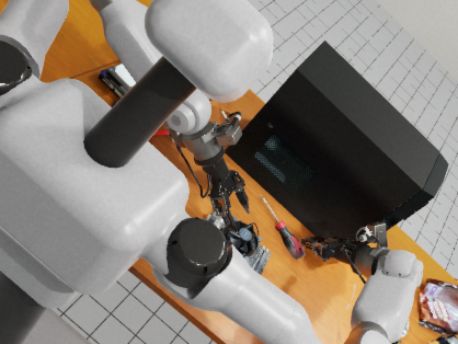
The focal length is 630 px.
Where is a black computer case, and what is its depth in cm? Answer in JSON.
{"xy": [350, 179], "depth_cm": 155.1}
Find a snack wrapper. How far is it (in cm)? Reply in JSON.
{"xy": [437, 312], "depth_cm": 178.1}
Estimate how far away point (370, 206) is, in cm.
157.2
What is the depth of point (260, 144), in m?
1.604
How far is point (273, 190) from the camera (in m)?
1.673
